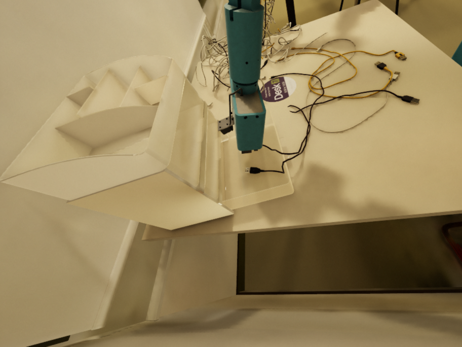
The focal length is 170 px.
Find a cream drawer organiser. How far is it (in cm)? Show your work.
Position in the image: (116, 145)
Edge pixels: (137, 221), (177, 64)
Size in pixels = sqrt((177 - 137)^2 + (221 - 64)^2) = 162 px
Real size: about 29.5 cm
Depth = focal length * real size / size in pixels = 170 * 29.5 / 162 = 31.0 cm
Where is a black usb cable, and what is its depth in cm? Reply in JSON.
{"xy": [407, 99], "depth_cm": 39.9}
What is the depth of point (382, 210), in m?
0.306
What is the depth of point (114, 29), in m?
0.471
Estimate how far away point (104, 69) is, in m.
0.323
